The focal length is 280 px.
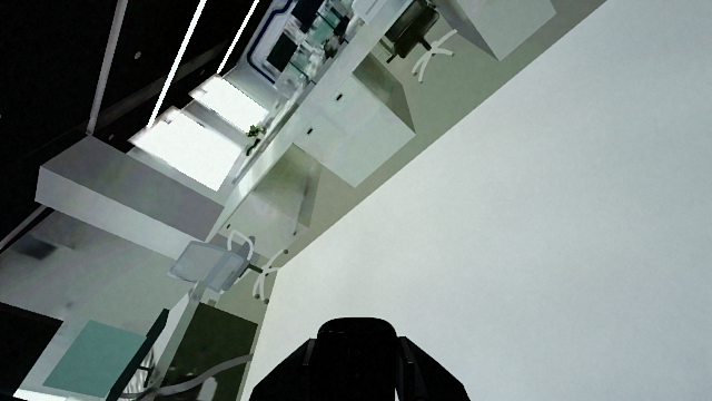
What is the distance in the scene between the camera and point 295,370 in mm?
110

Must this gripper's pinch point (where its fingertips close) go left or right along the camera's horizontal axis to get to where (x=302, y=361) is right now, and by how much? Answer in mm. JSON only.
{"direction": "left", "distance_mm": 24}

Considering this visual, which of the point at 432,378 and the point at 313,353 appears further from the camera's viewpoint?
the point at 313,353

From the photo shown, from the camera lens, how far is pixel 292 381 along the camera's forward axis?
104mm

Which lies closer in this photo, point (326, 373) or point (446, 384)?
point (446, 384)

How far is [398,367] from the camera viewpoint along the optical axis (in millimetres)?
128

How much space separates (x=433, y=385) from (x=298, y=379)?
5.3 centimetres

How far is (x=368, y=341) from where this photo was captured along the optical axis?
0.124 m

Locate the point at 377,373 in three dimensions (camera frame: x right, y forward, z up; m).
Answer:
(0.010, 0.127, -0.079)

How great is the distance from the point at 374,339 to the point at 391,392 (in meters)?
0.031

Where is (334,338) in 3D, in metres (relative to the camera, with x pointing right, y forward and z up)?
(-0.010, 0.124, -0.061)

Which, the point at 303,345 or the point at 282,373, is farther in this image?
the point at 303,345

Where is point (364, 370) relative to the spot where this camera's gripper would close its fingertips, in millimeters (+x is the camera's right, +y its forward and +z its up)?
(3, -14, 4)

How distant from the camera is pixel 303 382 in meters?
0.118

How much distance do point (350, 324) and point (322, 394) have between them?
0.119 feet

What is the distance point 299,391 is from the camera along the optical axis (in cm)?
11.5

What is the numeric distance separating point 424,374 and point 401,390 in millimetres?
26

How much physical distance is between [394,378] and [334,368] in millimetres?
29

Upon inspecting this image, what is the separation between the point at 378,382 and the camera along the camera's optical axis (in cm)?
12.8

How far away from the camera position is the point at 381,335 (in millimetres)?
124

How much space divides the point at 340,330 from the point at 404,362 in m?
0.030

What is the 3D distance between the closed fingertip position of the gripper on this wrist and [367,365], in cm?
1.6

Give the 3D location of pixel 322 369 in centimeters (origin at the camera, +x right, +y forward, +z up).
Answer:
(-1.6, 12.8, -7.8)

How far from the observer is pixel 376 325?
0.128 m
